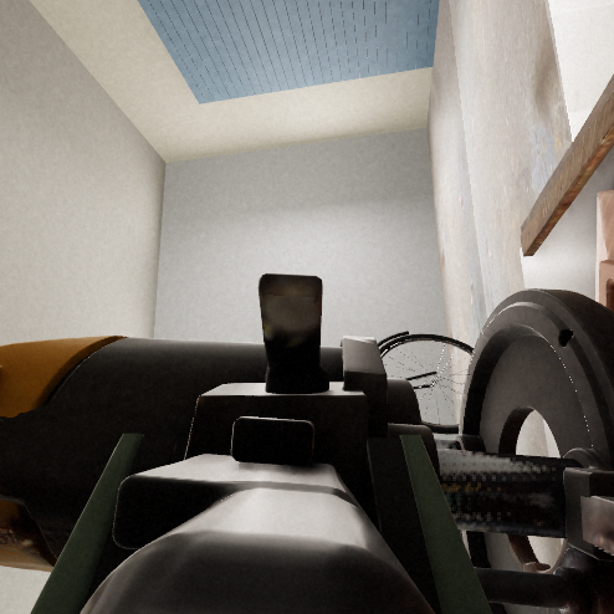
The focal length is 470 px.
The extra depth of the spot at pixel (480, 353) over the spot at pixel (358, 489) is 121 millimeters.
Seen from the camera, the spot at pixel (572, 164) lies at a depth of 351 millimeters.
Seen from the camera, the spot at pixel (515, 460) lies at a depth of 134 millimeters.
In the comparison between the spot at pixel (159, 393) and the spot at pixel (280, 609), the closer to the camera is the spot at pixel (280, 609).
The spot at pixel (515, 460) and the spot at pixel (280, 609) sit about 124 millimeters from each other.
Judging by eye, the spot at pixel (260, 400) is 127 millimeters from the camera.
